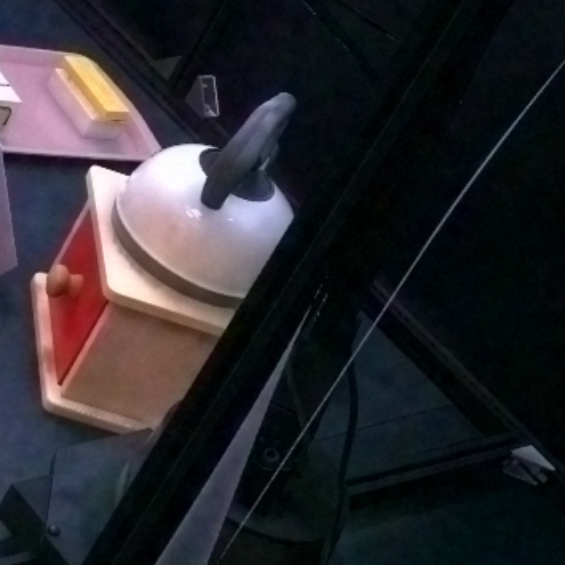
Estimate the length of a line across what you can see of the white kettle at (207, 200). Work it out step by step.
Real span ≈ 13.8 cm
Edges: (159, 280), (270, 99)
Span in pixels = √((270 - 159)² + (280 - 99)²) = 212 px
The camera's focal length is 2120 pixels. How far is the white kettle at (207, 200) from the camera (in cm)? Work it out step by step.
Depth = focal length × real span / span in pixels = 2120 × 13.8 / 212 = 138.0 cm
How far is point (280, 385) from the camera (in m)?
1.176
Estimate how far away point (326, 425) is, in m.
1.549
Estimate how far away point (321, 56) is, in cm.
173.6
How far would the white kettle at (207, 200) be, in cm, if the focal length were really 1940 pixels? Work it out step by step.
Depth = focal length × real span / span in pixels = 1940 × 13.8 / 212 = 126.3 cm
